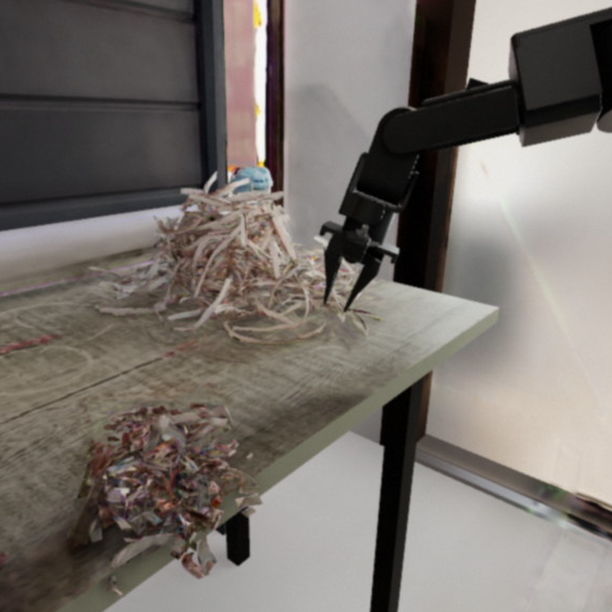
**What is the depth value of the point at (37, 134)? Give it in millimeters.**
854

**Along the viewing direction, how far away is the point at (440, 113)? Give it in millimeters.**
594

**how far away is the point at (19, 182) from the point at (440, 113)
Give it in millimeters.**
645

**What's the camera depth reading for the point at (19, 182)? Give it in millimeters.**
850

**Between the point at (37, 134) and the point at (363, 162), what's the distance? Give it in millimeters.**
533

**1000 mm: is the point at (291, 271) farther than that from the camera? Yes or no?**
no

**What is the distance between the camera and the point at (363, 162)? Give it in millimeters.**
656

